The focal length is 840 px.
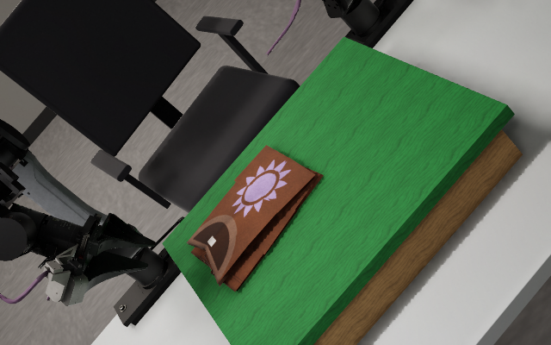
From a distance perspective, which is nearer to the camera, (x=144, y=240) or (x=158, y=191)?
(x=144, y=240)

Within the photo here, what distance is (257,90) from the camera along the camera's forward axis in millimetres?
2345

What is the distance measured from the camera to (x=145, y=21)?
2.48 m

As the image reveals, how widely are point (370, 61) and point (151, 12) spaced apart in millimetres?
1274

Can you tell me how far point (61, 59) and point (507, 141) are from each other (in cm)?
159.6

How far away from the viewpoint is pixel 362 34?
156.6 cm

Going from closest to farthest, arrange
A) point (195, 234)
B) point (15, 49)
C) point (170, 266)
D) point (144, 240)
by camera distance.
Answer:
point (144, 240), point (195, 234), point (170, 266), point (15, 49)

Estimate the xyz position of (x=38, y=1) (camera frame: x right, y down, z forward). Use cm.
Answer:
(-66.5, -47.9, 234.7)

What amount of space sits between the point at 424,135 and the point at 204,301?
0.41 m

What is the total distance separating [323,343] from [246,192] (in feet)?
1.02

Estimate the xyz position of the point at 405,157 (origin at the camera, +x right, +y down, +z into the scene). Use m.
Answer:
(0.179, -0.021, 1.151)

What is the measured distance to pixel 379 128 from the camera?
1.23m

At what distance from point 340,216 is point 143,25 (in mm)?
1480

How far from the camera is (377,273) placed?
3.647ft

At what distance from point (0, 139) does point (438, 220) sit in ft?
2.41

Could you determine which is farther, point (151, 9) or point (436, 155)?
point (151, 9)

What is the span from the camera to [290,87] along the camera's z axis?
7.430 ft

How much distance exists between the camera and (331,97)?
1375mm

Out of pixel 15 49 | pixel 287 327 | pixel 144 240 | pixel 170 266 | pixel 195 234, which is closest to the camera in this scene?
pixel 287 327

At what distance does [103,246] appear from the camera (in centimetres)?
116.0

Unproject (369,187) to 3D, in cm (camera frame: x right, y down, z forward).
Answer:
(13.1, 2.1, 116.5)

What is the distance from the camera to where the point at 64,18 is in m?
2.38

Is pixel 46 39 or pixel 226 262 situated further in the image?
pixel 46 39
